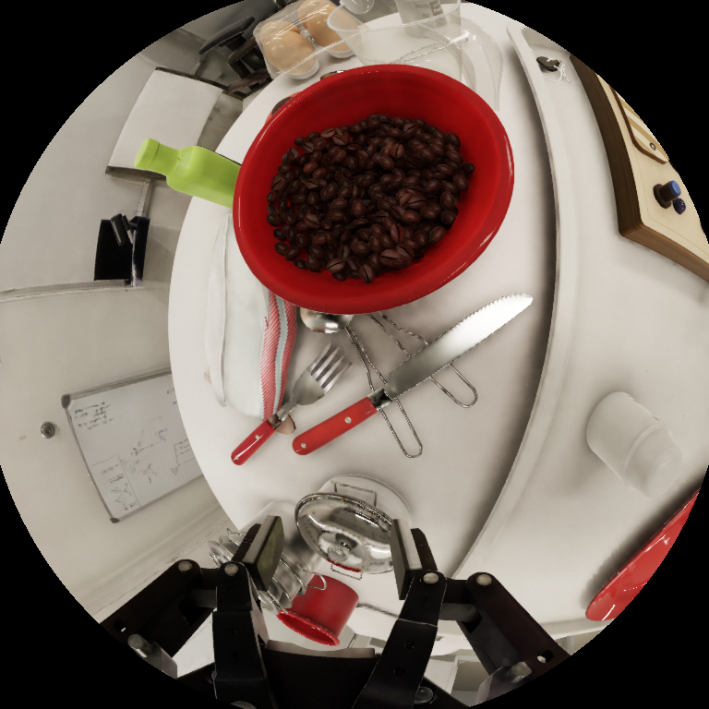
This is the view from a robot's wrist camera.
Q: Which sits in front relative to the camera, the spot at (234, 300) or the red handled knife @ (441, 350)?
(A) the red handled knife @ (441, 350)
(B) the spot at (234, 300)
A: A
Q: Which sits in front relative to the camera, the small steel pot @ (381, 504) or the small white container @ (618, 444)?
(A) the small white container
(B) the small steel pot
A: A
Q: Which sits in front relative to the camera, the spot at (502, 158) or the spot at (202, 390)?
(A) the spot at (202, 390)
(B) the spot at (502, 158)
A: B
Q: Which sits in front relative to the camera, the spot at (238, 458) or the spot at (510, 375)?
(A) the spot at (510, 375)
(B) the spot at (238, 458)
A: A
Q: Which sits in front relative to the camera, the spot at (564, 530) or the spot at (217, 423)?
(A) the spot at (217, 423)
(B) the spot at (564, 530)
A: B
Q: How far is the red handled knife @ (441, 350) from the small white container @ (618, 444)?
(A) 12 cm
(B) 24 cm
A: A
